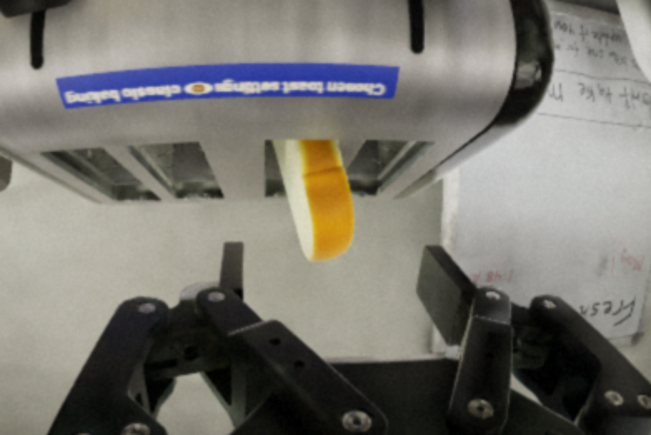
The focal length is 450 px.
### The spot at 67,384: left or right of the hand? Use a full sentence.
Compared with the jaws, the spot at 67,384 is off to the left.

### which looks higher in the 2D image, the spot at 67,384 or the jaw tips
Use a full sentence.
The jaw tips are higher in the 2D image.

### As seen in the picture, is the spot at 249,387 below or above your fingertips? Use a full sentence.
In the picture, the spot at 249,387 is below the fingertips.

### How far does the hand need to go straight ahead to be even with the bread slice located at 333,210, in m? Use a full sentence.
The fingertips would draw level with the bread slice located at 333,210 after a forward move of 0.044 meters.

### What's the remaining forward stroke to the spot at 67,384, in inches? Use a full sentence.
The forward offset of the spot at 67,384 from the gripper's fingertips along the approach axis is 7.2 inches.

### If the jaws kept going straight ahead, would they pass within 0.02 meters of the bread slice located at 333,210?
yep

